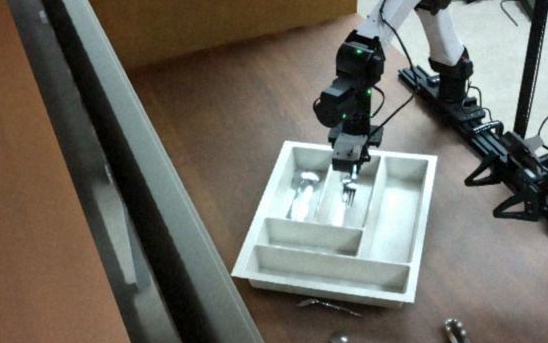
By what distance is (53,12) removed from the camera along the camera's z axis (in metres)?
1.726

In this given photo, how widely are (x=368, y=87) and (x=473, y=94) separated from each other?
1.953m

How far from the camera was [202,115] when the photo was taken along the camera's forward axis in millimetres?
2107

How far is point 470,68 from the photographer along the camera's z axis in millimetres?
1952

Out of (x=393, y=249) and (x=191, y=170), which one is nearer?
(x=393, y=249)

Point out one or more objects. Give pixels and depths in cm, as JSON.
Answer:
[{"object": "silver spoon", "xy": [313, 175], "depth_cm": 185.7}]

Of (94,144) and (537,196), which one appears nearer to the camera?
(537,196)

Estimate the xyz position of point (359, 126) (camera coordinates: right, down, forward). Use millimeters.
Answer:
(165, -87, 1669)

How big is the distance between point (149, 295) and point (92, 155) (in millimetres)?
812

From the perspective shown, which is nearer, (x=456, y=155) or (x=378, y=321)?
(x=378, y=321)

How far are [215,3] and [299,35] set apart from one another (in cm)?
26.1

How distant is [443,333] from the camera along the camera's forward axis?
4.991 ft

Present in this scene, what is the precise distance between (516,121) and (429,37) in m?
0.256

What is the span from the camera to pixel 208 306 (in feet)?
3.475

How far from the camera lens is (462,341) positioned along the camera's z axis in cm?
150.5

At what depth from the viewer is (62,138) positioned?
3.367 meters

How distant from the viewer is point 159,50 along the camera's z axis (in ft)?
7.614

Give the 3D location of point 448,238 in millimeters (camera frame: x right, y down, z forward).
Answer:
(344, 132, 1716)
